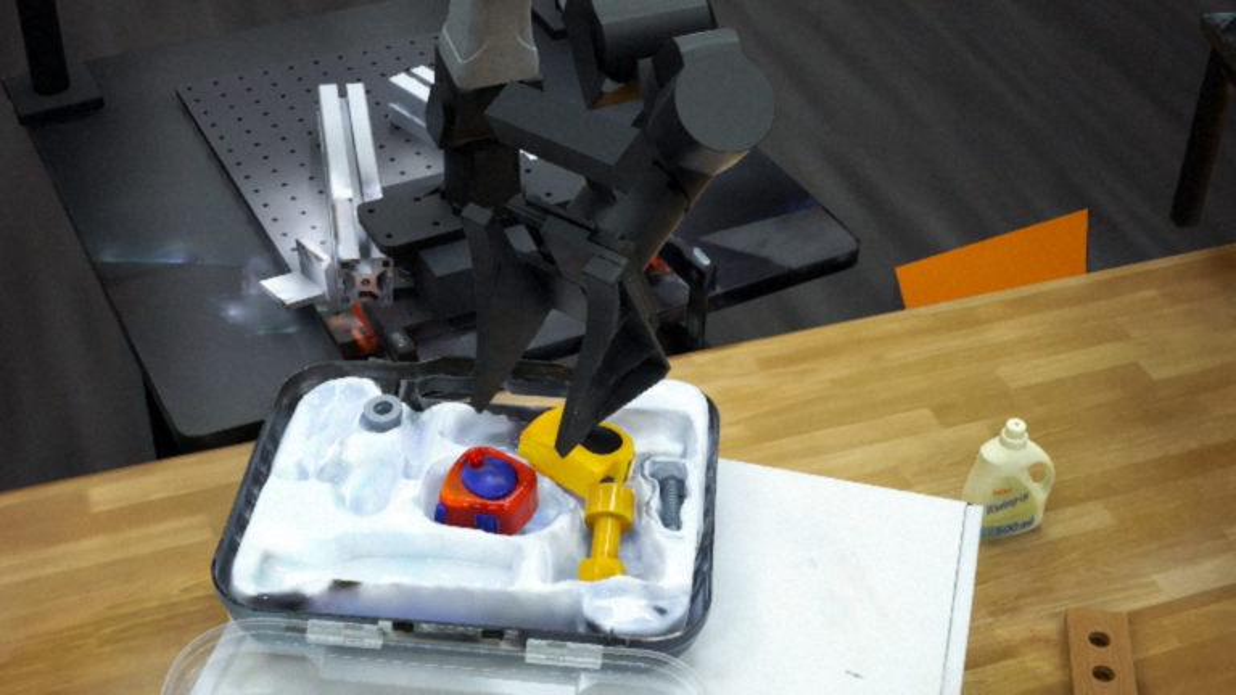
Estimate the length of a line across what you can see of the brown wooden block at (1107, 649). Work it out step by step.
True size ≈ 4.3 cm
Edge pixels: (1067, 654), (1131, 647)
Size in the image = √((1131 − 1067)² + (654 − 647)²) = 64 px
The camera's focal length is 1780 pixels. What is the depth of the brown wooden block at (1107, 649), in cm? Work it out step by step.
Depth = focal length × true size ÷ size in the image = 1780 × 4.3 ÷ 64 = 119.6 cm
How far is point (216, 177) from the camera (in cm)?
160.9
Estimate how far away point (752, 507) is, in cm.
112.3
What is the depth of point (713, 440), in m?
1.125
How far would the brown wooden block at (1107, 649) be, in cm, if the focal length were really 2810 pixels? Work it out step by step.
Depth = focal length × true size ÷ size in the image = 2810 × 4.3 ÷ 64 = 188.8 cm
